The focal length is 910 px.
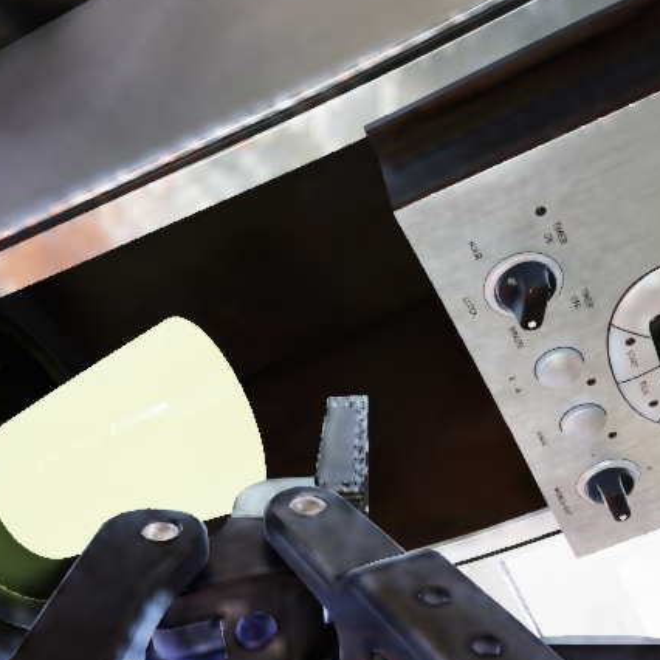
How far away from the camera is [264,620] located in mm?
121

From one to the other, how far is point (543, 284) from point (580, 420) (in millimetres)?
60

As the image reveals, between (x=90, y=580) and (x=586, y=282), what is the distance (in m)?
0.159

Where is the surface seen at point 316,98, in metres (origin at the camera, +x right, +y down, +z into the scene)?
(-0.003, -0.055, 0.220)

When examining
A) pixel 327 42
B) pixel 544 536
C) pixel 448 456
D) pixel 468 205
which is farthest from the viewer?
pixel 448 456

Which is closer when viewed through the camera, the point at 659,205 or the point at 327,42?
the point at 659,205

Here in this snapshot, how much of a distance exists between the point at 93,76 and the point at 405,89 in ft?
0.417

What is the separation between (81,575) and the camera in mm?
104

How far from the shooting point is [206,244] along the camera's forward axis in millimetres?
414

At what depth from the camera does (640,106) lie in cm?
19.9

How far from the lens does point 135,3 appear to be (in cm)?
33.7

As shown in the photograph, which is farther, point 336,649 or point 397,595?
point 336,649

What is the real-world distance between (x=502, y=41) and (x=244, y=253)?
221 millimetres

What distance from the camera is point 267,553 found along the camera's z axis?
11.8 cm

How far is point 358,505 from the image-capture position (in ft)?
0.414

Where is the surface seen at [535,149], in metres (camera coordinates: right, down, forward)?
(0.046, -0.040, 0.203)

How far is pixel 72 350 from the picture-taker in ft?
1.434

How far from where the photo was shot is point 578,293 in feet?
0.753

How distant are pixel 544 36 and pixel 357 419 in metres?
0.116

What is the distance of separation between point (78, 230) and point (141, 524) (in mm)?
144

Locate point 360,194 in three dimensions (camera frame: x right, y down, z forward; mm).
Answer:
(13, -60, 405)

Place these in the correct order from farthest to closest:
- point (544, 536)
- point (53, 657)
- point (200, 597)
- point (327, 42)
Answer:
point (544, 536)
point (327, 42)
point (200, 597)
point (53, 657)
